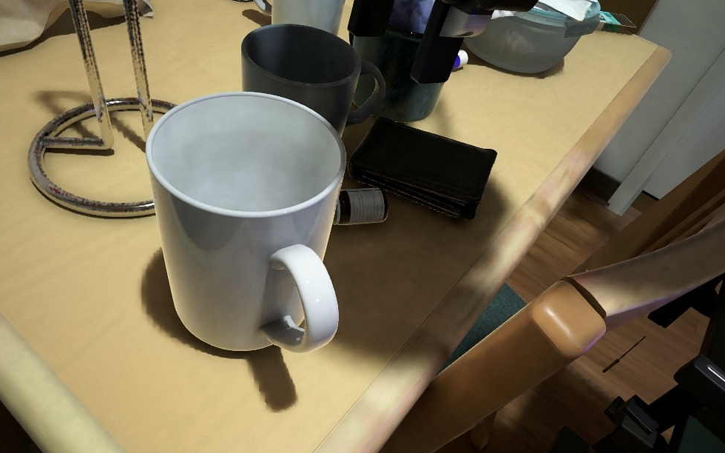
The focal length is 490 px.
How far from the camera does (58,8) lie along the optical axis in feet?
1.472

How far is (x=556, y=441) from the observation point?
3.328 feet

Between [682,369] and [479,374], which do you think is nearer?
[479,374]

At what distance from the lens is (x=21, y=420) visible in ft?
0.823

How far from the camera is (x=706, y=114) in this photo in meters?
1.609

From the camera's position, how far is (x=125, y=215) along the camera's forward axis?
33.5 cm

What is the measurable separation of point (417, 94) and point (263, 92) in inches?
6.68

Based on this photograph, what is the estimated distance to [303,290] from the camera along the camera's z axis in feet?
0.647

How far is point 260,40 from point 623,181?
1609 millimetres

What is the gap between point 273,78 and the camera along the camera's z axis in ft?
1.090

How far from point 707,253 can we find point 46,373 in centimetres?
36.0

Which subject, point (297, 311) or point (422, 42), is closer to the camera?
point (422, 42)

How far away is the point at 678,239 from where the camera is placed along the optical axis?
45.7cm

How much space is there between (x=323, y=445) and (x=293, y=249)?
11.7 cm

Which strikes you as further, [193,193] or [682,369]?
[682,369]

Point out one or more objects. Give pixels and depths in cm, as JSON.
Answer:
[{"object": "large white mug", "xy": [255, 260], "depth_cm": 21.7}, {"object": "metal paper towel holder", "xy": [100, 103], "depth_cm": 34.2}, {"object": "small bottle", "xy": [367, 204], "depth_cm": 35.9}, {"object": "flat black case", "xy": [465, 162], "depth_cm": 40.3}, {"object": "small box", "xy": [628, 29], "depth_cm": 75.8}]

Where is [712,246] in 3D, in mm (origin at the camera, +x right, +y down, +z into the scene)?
(195, 11, 275)

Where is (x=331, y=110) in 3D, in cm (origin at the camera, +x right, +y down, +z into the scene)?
(-2.2, -8.4, 35.8)
